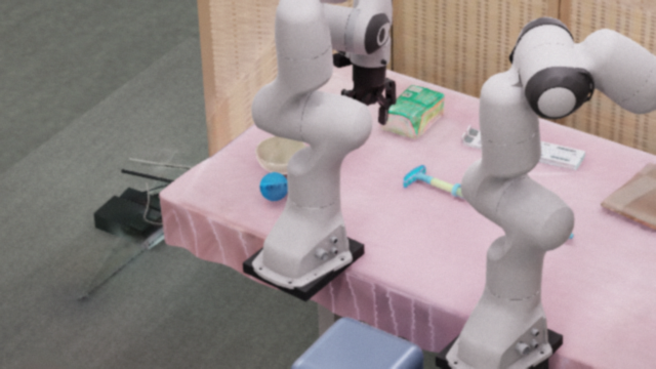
> If you measured straight from the white folded laptop stand located at (572,158) to the green tissue pack located at (407,117) with a ruler, what would you get?
[1] 0.79 m
[2] 0.10 m
[3] 0.20 m
[4] 0.39 m
4
> What depth does the camera see the white folded laptop stand located at (572,158) at?
[1] 4.37 m
[2] 7.29 m
1
> What is the true 3D distance from the black box located at (133,222) to the blue ball located at (277,186)?
[1] 0.60 m
[2] 1.23 m
2
> camera to the blue ball located at (277,186) distance pls
[1] 0.91 m
[2] 9.21 m
[3] 1.96 m
[4] 4.25 m
4
> Looking at this photo, what's the depth of the green tissue pack located at (407,117)?
[1] 9.29 m
[2] 40.28 m
[3] 19.34 m
[4] 4.46 m
4
